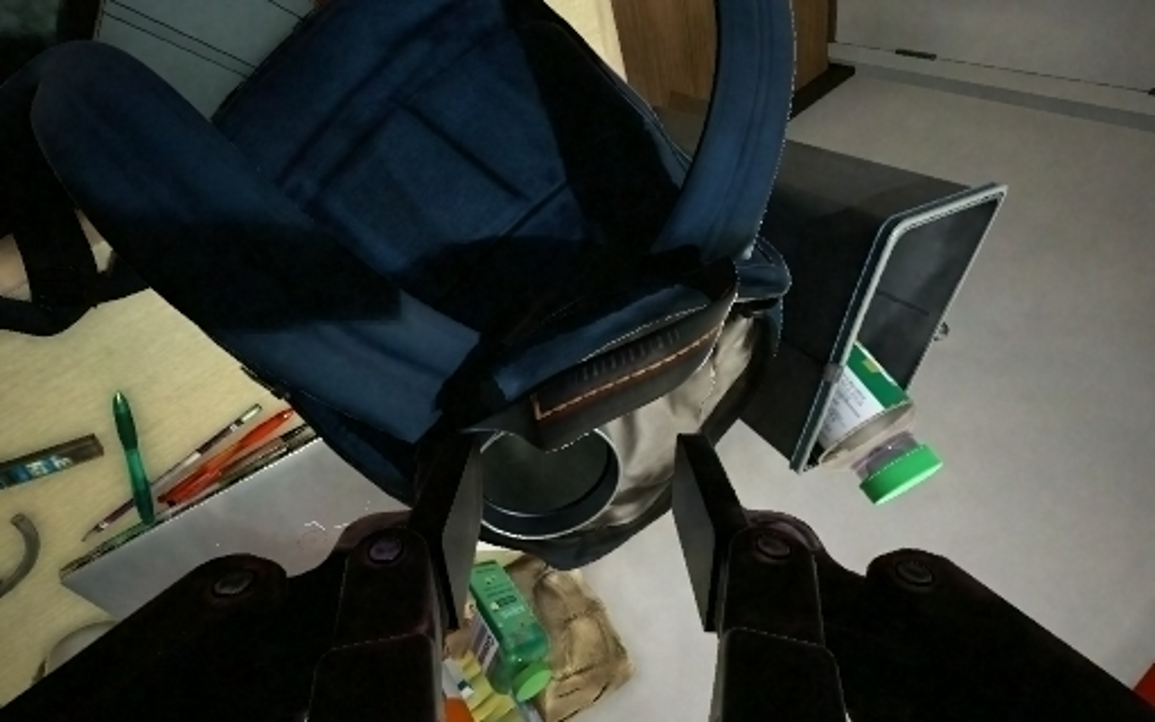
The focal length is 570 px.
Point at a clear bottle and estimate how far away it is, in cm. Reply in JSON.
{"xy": [849, 429], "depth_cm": 42.3}
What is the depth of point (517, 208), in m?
0.342
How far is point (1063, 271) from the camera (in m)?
1.202
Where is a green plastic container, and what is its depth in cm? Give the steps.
Position in the image: (524, 657)
Edges: (471, 649), (532, 613)
Size in the image = √((532 - 471)² + (649 - 613)²) = 71 px
Actual size ≈ 10.1 cm
Distance from the camera = focal length × actual size / size in the image = 570 × 10.1 / 71 = 81.1 cm
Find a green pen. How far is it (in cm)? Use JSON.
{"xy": [129, 429], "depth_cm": 48.0}
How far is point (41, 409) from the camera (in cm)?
44.6
